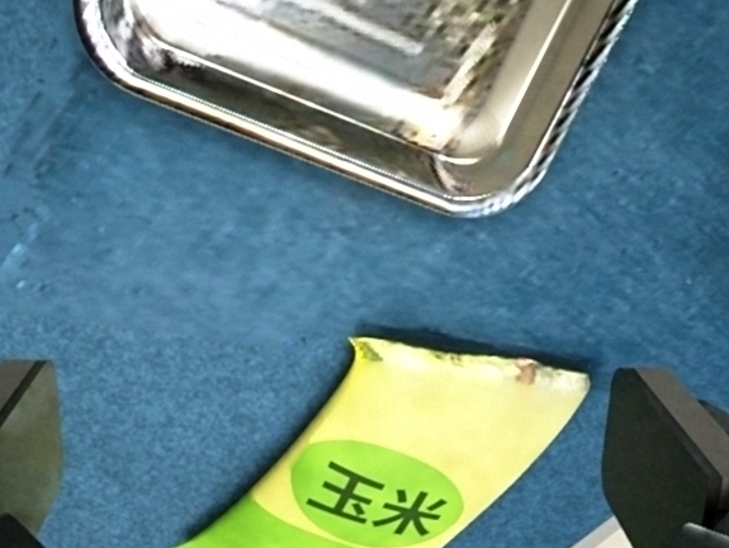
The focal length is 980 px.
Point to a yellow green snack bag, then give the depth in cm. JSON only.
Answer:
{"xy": [391, 513], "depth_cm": 45.8}

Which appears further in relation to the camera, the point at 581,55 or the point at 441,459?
the point at 441,459

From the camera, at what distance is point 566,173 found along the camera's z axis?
0.422 m

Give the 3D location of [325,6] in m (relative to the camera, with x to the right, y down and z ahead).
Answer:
(-0.016, -0.102, 0.382)

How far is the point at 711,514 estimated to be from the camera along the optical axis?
0.115 meters

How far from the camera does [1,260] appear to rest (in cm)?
41.8

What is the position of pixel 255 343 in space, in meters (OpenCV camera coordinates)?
(-0.050, 0.032, 0.447)

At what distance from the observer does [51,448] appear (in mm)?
143

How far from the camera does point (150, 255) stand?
0.423 meters

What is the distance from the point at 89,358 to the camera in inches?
17.46

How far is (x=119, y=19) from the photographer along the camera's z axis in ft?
1.214

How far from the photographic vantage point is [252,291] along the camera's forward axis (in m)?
0.435

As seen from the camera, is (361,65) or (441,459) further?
(441,459)

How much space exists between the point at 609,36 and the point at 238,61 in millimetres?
141

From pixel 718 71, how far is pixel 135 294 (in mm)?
261

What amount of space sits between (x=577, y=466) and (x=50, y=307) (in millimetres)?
268

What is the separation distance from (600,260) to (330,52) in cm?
15.3

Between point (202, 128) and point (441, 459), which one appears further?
point (441, 459)
